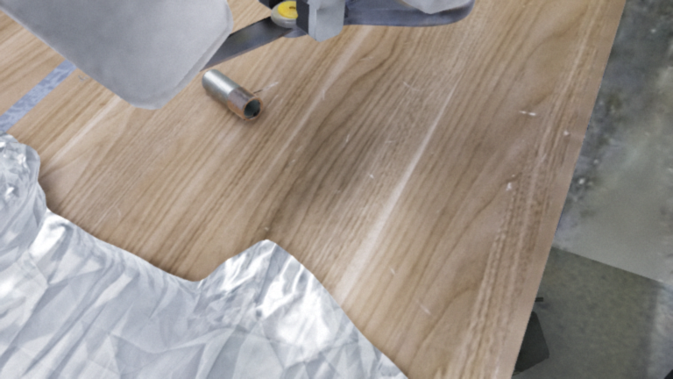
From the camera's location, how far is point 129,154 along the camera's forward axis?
1.620 feet

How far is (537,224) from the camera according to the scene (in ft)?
1.38

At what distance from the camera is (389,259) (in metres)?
0.41

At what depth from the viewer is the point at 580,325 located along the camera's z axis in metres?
1.28

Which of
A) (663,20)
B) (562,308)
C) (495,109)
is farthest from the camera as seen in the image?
(562,308)

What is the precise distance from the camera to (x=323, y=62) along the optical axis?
0.55 metres

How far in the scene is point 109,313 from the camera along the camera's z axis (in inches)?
15.51

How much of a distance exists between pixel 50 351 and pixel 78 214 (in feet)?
0.38

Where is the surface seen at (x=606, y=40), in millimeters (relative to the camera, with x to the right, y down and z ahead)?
(253, -139, 545)

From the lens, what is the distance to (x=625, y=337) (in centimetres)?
126.1

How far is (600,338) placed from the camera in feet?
4.15

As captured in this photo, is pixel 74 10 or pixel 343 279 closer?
pixel 74 10

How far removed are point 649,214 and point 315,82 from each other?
965 millimetres

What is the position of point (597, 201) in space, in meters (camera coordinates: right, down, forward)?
(0.560, 0.025, 1.252)

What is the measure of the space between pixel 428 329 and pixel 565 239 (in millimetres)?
1120

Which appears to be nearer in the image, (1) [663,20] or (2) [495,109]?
(2) [495,109]

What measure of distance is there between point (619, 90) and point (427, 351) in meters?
0.86
